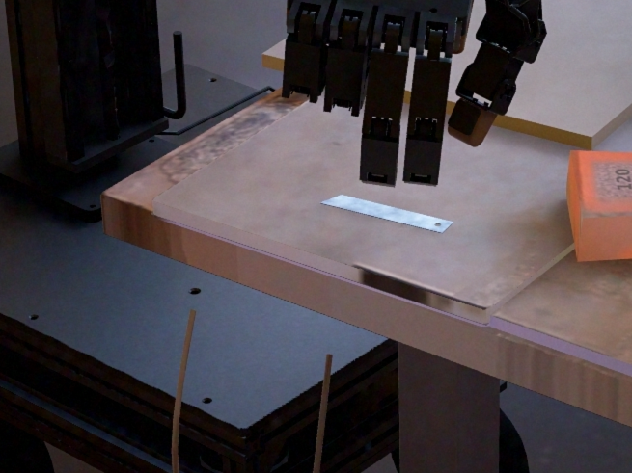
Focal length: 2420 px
how far away is the orange sanding block near (601, 180) from the camera in this shot
Spell it out.
=> One hundred seventy-one centimetres.
Quick one: the metal scraper blade near (374, 207) nearer the lens than the point at (34, 445)? Return a boolean.
=> True
Is the point at (254, 192) nearer to the camera than the point at (239, 365), or the other way round?
=> The point at (254, 192).
please estimate depth for the point at (19, 200)
Spell it out.
=> Two hundred sixty-one centimetres.
Ranking the point at (501, 450) and the point at (500, 62) by distance from the camera, which comes out farther?
=> The point at (501, 450).
In this picture, how far from the camera is the point at (594, 125)? Spell it out.
=> One hundred eighty-four centimetres.
Now find how far the orange sanding block near (601, 180) is from the point at (254, 192). Spell it out.
=> Twenty-six centimetres.
